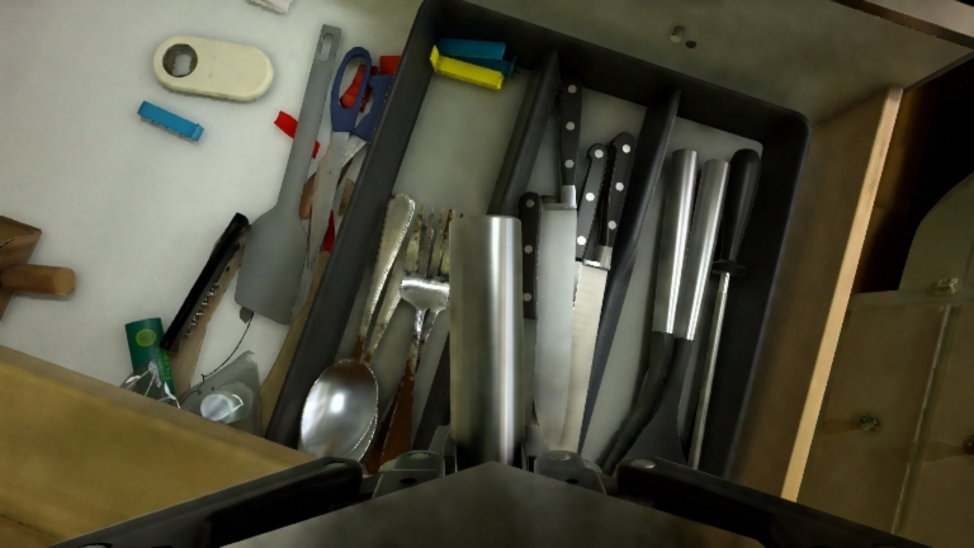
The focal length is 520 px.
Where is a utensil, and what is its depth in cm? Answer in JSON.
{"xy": [685, 159], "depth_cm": 43.5}
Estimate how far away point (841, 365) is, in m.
1.092
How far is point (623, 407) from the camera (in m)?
0.432
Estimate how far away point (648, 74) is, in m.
0.424
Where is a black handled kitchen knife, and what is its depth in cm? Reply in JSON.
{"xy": [624, 156], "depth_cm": 43.7}
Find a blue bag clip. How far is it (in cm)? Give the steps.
Position in the image: (452, 48)
Opposite edges: (441, 39), (514, 63)
Apparent size = √((514 − 441)² + (63 − 39)²) = 77 px
Actual size ≈ 6.6 cm
Depth = focal length × actual size / apparent size = 520 × 6.6 / 77 = 44.6 cm
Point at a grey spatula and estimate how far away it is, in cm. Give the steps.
Position in the image: (279, 227)
Opposite edges: (261, 314), (325, 24)
Apparent size = √((325 − 261)² + (314 − 24)²) = 297 px
Actual size ≈ 26.3 cm
Depth = focal length × actual size / apparent size = 520 × 26.3 / 297 = 46.0 cm
